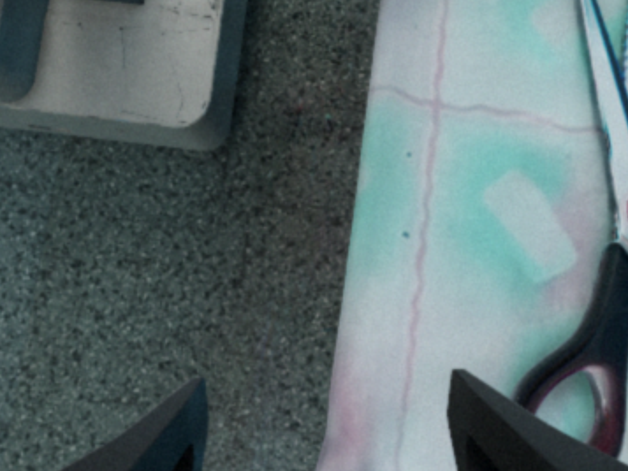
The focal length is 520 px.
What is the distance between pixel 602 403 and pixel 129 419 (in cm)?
100.5

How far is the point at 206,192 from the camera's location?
3.404 feet

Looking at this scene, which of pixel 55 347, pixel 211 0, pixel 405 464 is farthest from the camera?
pixel 55 347

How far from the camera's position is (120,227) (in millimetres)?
1036

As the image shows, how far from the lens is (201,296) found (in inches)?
40.60

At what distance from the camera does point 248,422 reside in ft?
3.359

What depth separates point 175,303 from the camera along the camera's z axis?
103.1cm

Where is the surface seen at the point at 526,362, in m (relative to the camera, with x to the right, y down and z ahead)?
(0.077, 0.046, 0.190)

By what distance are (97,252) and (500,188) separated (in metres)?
0.981

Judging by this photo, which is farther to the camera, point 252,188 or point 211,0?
point 252,188

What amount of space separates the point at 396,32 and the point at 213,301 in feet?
2.927

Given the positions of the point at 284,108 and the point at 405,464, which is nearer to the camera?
the point at 405,464

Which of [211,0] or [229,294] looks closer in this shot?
[211,0]

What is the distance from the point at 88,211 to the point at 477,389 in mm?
1054

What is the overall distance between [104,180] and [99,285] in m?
0.211

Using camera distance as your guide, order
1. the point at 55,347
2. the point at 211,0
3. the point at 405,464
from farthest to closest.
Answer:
1. the point at 55,347
2. the point at 211,0
3. the point at 405,464

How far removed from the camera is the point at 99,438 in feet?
3.358

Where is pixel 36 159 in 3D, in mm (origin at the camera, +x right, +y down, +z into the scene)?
(-563, -156, 1040)

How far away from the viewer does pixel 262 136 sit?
40.98 inches

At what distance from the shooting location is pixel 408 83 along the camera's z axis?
0.636 ft

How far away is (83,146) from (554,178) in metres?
1.028

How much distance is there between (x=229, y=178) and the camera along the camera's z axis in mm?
1038

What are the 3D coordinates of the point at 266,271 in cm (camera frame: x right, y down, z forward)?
(-9.5, 7.0, 103.3)
